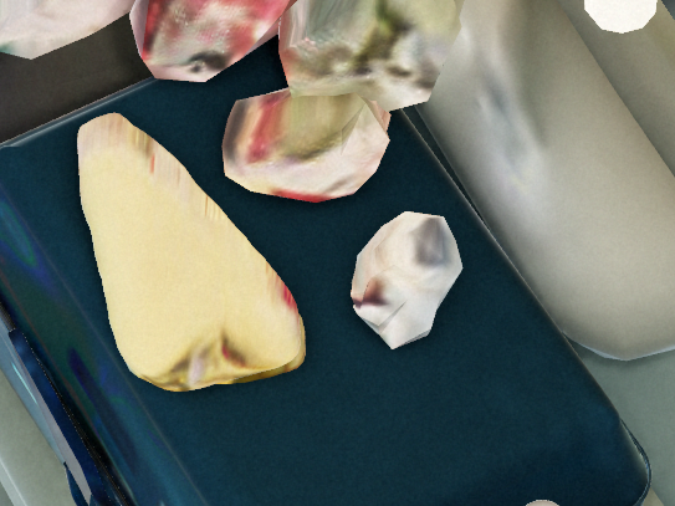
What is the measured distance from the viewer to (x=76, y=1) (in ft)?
15.650

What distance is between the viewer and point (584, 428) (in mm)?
4515

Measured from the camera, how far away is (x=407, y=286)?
4529 millimetres

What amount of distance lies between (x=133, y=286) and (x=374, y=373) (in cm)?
24.7

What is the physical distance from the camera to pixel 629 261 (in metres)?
4.603

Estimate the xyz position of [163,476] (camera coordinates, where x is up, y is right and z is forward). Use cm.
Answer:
(-21.5, -16.7, 452.2)

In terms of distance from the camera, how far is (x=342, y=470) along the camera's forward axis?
4.462 metres

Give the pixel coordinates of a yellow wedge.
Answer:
[151,230]

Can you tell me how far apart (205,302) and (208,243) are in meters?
0.066

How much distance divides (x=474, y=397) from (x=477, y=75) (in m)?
0.362

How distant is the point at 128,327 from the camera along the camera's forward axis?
178.06 inches

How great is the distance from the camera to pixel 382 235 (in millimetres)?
4550

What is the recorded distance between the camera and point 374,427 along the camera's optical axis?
14.737 ft

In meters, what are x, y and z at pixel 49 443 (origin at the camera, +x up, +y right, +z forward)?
(-0.194, -0.295, 4.815)

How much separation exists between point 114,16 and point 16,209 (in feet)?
0.822
